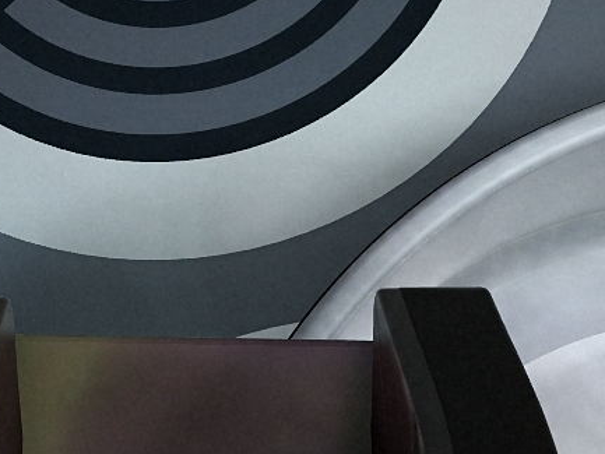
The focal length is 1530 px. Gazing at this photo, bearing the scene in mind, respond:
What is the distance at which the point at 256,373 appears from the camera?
0.316 feet

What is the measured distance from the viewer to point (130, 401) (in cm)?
9.6

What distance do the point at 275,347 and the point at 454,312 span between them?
14 millimetres

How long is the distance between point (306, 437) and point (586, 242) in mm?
109

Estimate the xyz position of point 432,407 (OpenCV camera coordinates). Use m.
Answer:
(0.007, 0.009, 0.078)

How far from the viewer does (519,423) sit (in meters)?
0.08

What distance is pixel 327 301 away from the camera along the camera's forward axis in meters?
0.14

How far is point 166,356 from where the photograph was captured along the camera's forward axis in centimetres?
9.6

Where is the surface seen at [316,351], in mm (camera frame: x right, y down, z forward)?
(1, 8, 96)

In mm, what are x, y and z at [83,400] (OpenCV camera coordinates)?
(-14, 11, 96)

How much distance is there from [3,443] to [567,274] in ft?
0.40

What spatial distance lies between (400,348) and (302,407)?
1.4 centimetres

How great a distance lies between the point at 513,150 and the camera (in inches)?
5.74

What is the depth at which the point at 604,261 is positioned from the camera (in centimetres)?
19.9

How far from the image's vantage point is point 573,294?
0.20m

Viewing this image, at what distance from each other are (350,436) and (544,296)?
0.11 metres

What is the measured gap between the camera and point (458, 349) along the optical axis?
0.273ft
